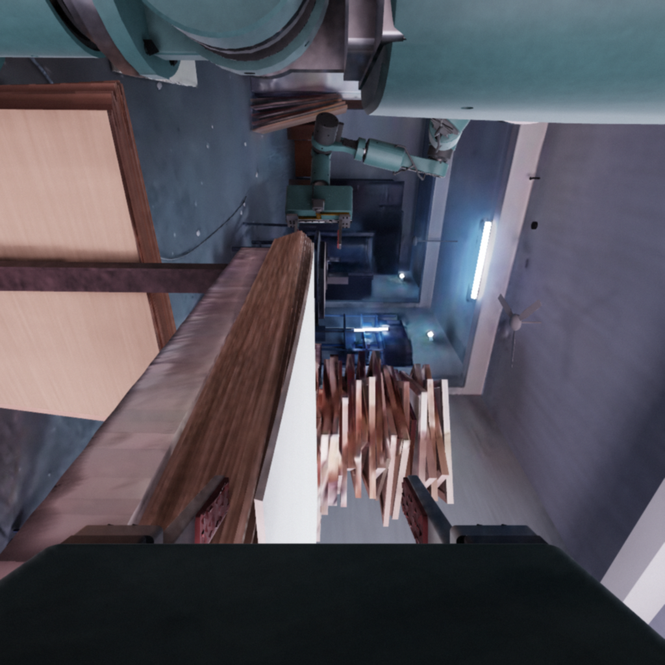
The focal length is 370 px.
Input: What's the depth to the pale top panel located at x=297, y=514?
a: 10.8 cm
b: 18.3 cm
c: 31.1 cm
Output: c
Input: Between the pale top panel located at x=297, y=514 and the surface at x=540, y=623, how far is it?
a: 43.8 cm
b: 26.6 cm
Output: b
Input: How far do you reckon the surface at x=612, y=658 is from the surface at x=656, y=42?
a: 71.4 cm
b: 39.3 cm
c: 21.6 cm
d: 11.9 cm
Output: c
Input: How far is the surface at x=612, y=658 from where the picture was taken?
a: 1.8 cm
b: 6.5 cm
c: 3.5 cm
Output: b
Input: Say the depth of the surface at x=656, y=42.
a: 15.2 cm
b: 27.7 cm
c: 4.6 cm
d: 8.4 cm
Output: a
Input: So how far away from us is the surface at x=617, y=69 in this picture?
a: 7.8 cm
b: 3.7 cm
c: 16.7 cm
Output: c
Input: Which one is closer to the lens, the surface at x=148, y=510 or the surface at x=645, y=658, in this image?
a: the surface at x=148, y=510
b: the surface at x=645, y=658
Output: b
